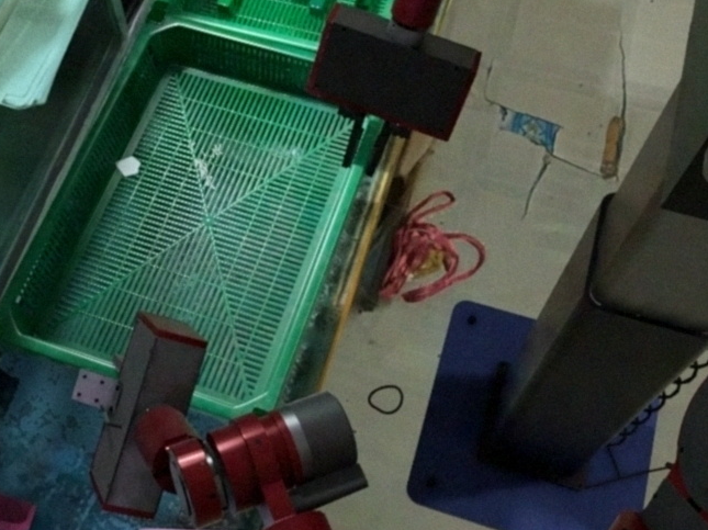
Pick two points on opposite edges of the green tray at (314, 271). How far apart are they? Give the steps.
Physical size ≈ 29.0 cm
Opposite edges: (69, 169), (330, 265)
Size in pixels = √((330 - 69)² + (265 - 169)²) = 278 px
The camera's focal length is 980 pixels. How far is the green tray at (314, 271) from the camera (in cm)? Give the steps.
Distance from the camera = focal length · physical size / size in pixels = 980 · 29.0 / 278 = 102.2 cm
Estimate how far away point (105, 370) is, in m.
0.918
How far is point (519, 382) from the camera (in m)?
1.612
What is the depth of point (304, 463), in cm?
65.2
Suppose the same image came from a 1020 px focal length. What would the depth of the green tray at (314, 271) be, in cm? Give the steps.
Distance from the camera = focal length · physical size / size in pixels = 1020 · 29.0 / 278 = 106.4 cm
